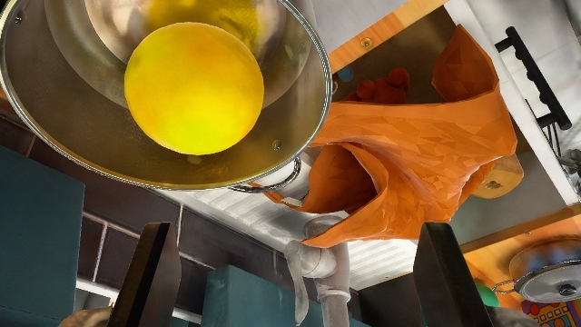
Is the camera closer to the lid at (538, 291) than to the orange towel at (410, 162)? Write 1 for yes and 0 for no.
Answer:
0
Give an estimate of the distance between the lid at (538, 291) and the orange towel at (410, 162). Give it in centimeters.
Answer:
Approximately 33cm.
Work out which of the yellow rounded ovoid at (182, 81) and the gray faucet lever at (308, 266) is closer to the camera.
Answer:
The yellow rounded ovoid.
